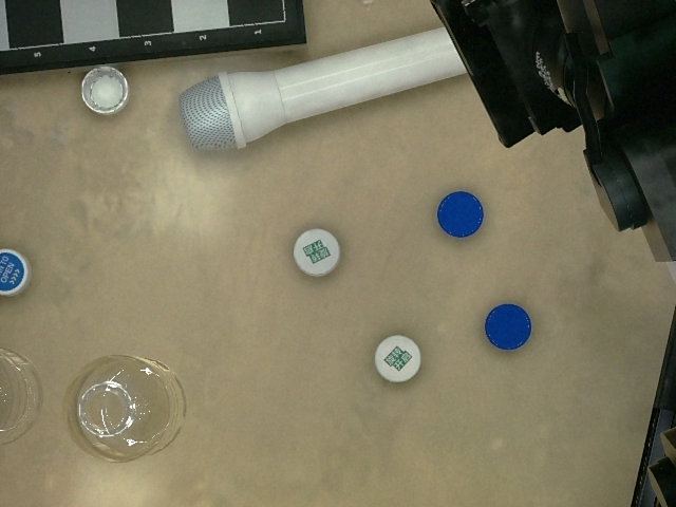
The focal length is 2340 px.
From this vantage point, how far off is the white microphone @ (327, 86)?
1.48 meters.
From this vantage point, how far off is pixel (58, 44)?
1.50 meters.
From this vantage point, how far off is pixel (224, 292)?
1.51 meters.
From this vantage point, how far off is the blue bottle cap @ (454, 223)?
1.50 meters.
